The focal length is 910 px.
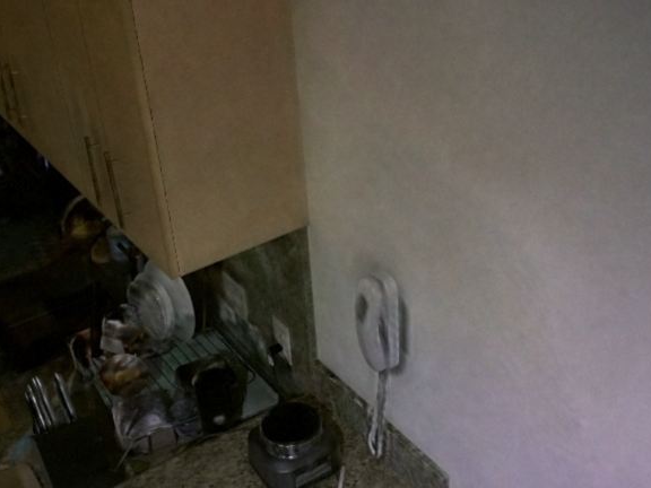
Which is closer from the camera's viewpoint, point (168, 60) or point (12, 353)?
point (168, 60)

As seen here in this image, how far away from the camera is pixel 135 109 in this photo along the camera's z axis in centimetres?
158.2

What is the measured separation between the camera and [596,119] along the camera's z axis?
113.9 cm

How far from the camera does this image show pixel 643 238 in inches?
44.97

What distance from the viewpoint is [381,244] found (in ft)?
5.51

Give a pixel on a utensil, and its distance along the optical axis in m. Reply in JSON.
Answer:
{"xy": [44, 393], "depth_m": 1.935}

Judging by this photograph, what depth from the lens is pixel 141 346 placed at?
2.43m

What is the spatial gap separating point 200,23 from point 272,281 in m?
0.73

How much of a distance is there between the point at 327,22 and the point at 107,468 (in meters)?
1.07

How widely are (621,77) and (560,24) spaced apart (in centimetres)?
10.8

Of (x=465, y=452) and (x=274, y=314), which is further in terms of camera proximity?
(x=274, y=314)

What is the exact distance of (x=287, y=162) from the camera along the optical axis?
70.67 inches

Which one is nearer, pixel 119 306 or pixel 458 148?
pixel 458 148

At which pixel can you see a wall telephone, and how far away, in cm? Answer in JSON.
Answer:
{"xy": [389, 343], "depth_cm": 173.2}

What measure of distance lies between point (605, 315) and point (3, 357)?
5.983 feet

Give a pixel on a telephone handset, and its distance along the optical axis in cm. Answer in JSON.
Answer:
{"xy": [370, 320], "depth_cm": 168.5}

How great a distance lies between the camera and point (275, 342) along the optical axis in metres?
2.22

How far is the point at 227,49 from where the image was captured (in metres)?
1.61

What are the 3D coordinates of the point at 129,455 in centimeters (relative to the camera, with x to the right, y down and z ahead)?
(-46.0, 49.7, 211.7)

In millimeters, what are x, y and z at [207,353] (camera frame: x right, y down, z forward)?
(-325, 300, 2482)
